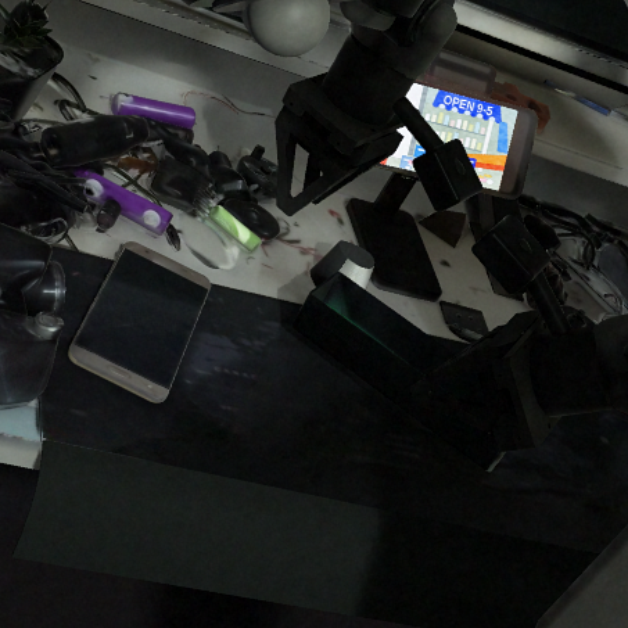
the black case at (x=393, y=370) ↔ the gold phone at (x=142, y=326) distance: 0.181m
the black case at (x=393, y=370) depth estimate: 0.963m
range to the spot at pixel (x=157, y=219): 1.022m
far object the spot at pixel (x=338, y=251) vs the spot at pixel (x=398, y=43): the spot at pixel (x=338, y=251)
